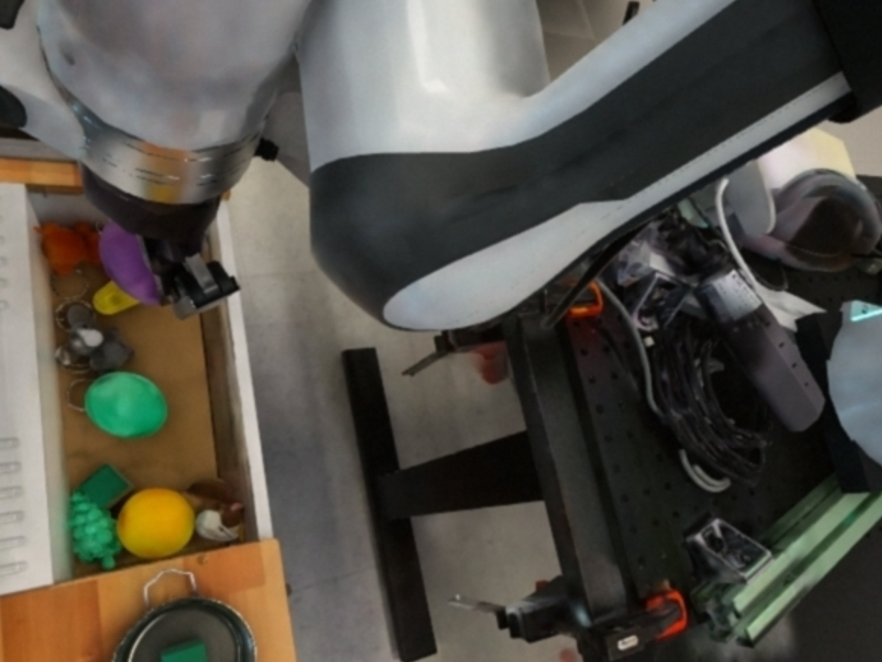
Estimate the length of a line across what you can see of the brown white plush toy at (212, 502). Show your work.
Actual size ≈ 6.3 cm
Opposite edges: (201, 478), (230, 539)
Size in pixels = √((230 − 201)² + (539 − 478)²) = 68 px
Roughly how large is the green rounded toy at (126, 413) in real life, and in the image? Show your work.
Actual size ≈ 5.8 cm
Opposite edges: (126, 371), (126, 437)
Size in pixels = 437 − 371 = 66 px
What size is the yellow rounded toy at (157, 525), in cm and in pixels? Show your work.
Actual size ≈ 6.1 cm
Opposite edges: (130, 498), (180, 548)
Size in pixels = √((180 − 130)² + (548 − 498)²) = 71 px
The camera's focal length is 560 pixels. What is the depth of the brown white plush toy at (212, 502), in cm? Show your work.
Distance from the camera = focal length × actual size ÷ size in pixels = 560 × 6.3 ÷ 68 = 51.9 cm
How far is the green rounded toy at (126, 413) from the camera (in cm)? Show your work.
Distance from the camera = focal length × actual size ÷ size in pixels = 560 × 5.8 ÷ 66 = 49.2 cm
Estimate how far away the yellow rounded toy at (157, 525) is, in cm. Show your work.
Distance from the camera = focal length × actual size ÷ size in pixels = 560 × 6.1 ÷ 71 = 48.1 cm
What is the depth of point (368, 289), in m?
0.19
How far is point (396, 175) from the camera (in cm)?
17.0
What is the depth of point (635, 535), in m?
0.46
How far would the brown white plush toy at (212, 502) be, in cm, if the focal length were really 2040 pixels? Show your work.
Distance from the camera = focal length × actual size ÷ size in pixels = 2040 × 6.3 ÷ 68 = 189.0 cm
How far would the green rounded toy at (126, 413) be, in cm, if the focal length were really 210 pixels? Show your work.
Distance from the camera = focal length × actual size ÷ size in pixels = 210 × 5.8 ÷ 66 = 18.5 cm
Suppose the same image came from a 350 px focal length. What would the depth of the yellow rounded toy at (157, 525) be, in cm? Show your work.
Distance from the camera = focal length × actual size ÷ size in pixels = 350 × 6.1 ÷ 71 = 30.1 cm
